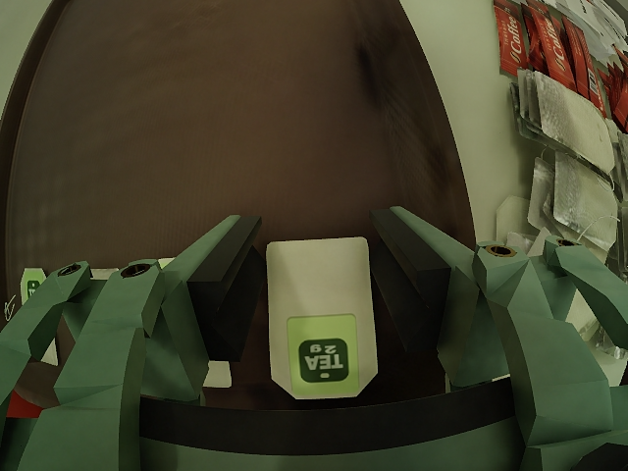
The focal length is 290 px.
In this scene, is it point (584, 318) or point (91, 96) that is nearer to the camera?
point (584, 318)

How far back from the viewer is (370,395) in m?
0.106

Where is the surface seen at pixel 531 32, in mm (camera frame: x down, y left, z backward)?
(-147, -157, -128)

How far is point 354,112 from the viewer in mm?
128

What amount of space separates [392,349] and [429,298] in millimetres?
74

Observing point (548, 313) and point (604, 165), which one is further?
point (604, 165)

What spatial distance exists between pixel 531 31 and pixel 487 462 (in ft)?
0.811

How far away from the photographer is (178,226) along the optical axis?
0.124 metres

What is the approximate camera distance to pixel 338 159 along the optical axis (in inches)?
4.96

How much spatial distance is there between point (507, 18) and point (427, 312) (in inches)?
8.99

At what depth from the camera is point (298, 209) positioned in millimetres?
124

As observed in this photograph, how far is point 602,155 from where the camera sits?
0.287ft

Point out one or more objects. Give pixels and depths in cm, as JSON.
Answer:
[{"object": "coffee stick", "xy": [506, 17], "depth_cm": 13.5}, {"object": "white tea bag", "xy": [588, 125], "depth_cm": 8.8}]

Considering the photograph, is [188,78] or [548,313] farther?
[188,78]

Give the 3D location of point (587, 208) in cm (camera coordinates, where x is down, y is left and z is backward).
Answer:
(-1.3, -13.5, -9.6)

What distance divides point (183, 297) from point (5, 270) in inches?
8.25

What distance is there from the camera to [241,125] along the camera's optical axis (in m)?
0.128

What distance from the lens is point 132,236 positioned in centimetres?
12.4
